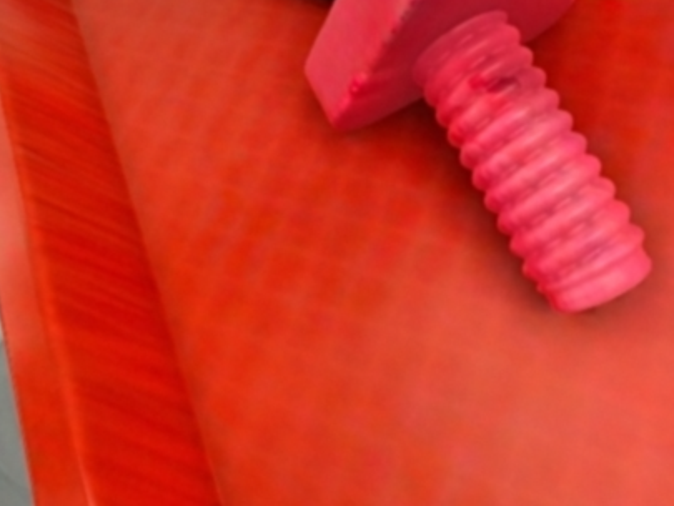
In camera coordinates, the spot at (410, 37) has a depth of 67mm.
In camera coordinates, the spot at (538, 138) has a depth of 69mm.
The estimated distance from the spot at (631, 35) to the spot at (538, 138) is 43mm.
The spot at (445, 124) is at a depth of 79mm.
As the crow flies, the spot at (15, 220) to the spot at (445, 124) is 74mm.
Measured from the camera, the spot at (631, 35) is 89mm away.
